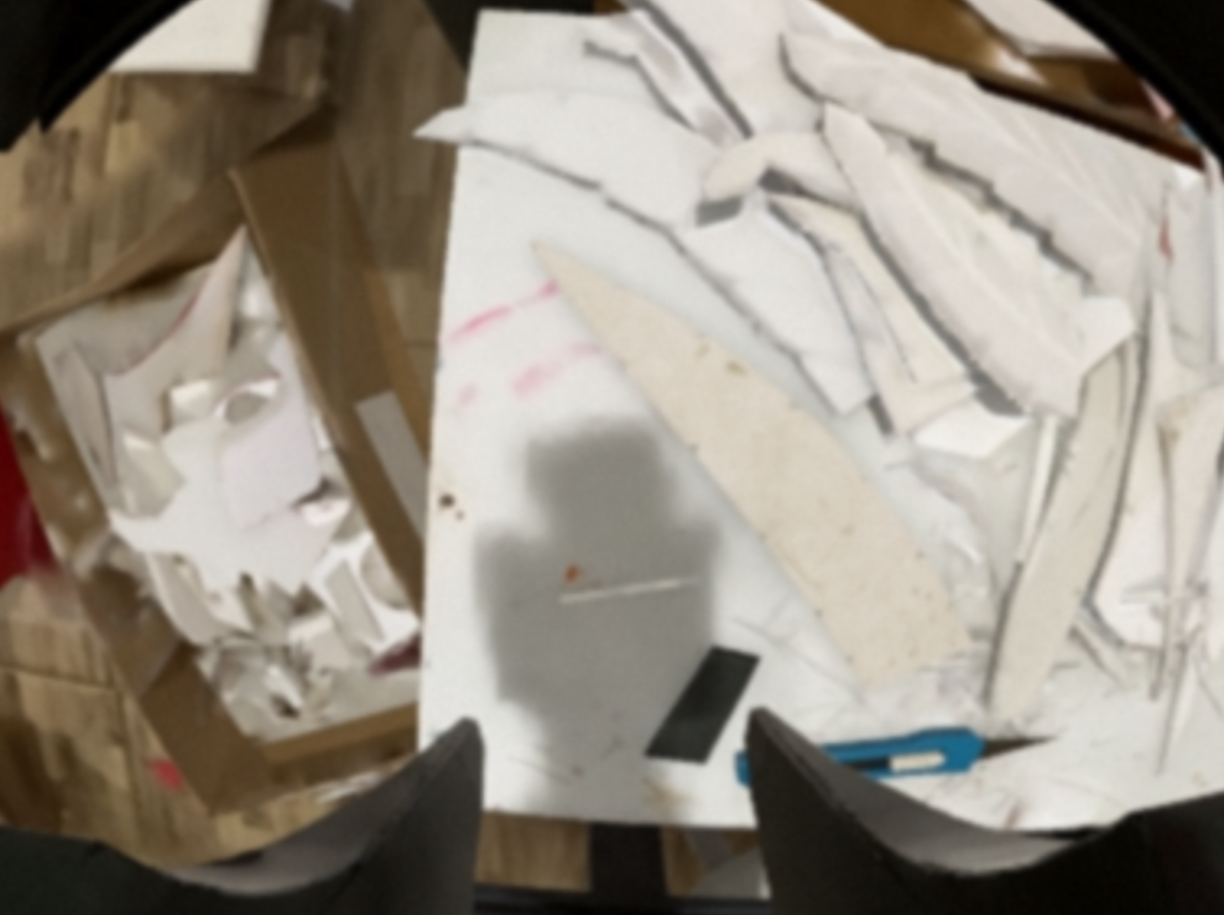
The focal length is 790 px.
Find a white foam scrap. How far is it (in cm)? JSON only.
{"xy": [855, 79], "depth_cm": 28.3}
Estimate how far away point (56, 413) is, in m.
0.66
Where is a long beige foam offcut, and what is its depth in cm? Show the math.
Pixel: (806, 527)
Opposite edges: (711, 473), (800, 406)
Apparent span = sqrt((800 - 711)^2 + (473 - 406)^2) = 111 px
Real span ≈ 5.4 cm
Distance = focal length * real span / apparent span = 790 * 5.4 / 111 = 38.4 cm
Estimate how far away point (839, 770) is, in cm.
10.7
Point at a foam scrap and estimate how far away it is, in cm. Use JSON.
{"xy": [277, 459], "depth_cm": 66.3}
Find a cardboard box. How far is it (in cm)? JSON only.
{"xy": [345, 365], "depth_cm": 68.9}
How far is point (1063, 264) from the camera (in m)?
0.34
